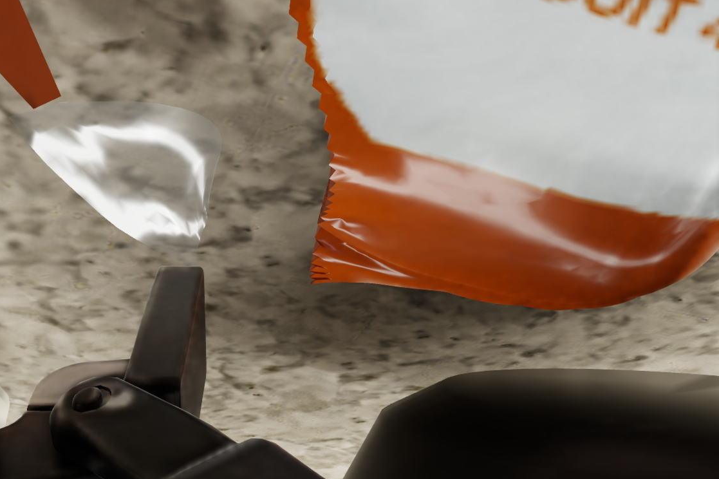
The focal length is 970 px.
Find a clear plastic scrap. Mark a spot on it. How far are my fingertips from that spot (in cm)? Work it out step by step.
Where the fingertips would meet: at (457, 293), depth ≈ 17.2 cm
Clear plastic scrap: at (109, 141), depth ≈ 18.2 cm
Ahead = object depth − fingertip depth = 18.2 − 17.2 = 1.0 cm
Right of the fingertips ≈ -6.3 cm
Down from the fingertips ≈ -2.7 cm
Distance = √(ahead² + right² + down²) = √(1.0² + (-6.3)² + (-2.7)²) = 6.9 cm
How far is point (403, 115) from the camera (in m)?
0.160
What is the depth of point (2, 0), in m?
0.173
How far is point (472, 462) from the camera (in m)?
0.215
